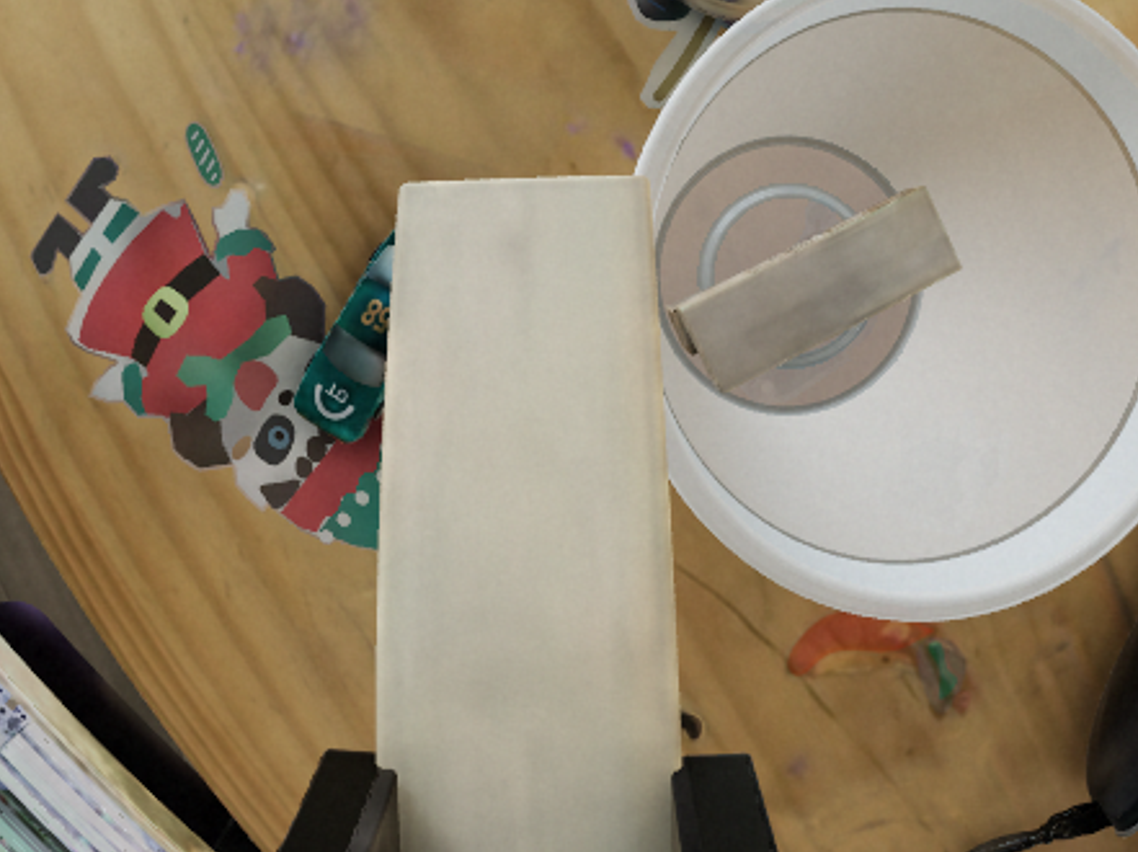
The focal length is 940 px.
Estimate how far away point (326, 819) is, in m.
0.061
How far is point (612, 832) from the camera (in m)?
0.067
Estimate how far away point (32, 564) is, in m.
1.244
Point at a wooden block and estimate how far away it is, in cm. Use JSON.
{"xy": [491, 453], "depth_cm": 7.9}
